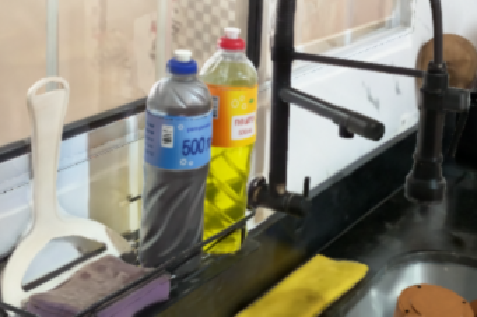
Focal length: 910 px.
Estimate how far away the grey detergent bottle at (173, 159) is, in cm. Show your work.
Real size: about 6.4 cm
Endpoints: (144, 158), (209, 161)
Size in the image = sqrt((209 - 144)^2 + (161 - 158)^2) = 65 px
Depth = focal length * real size / size in the image = 910 * 6.4 / 65 = 89.6 cm
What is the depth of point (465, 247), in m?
1.477
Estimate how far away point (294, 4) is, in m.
1.175
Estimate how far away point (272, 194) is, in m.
1.225
